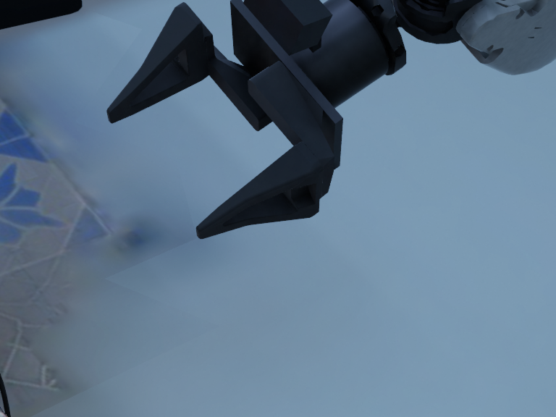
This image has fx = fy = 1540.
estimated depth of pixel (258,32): 91cm
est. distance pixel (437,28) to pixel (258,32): 12cm
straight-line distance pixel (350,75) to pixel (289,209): 9cm
